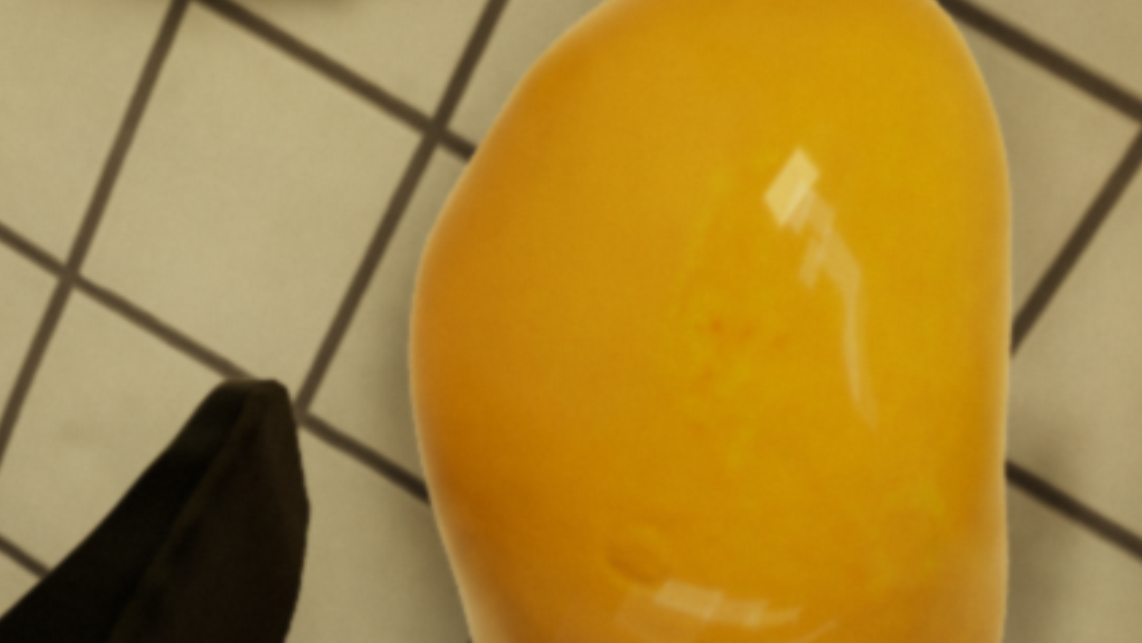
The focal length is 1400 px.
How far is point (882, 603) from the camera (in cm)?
13.5
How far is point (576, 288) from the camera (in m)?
0.129
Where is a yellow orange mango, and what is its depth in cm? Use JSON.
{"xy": [655, 421], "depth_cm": 12.7}
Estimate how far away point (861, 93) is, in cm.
12.7
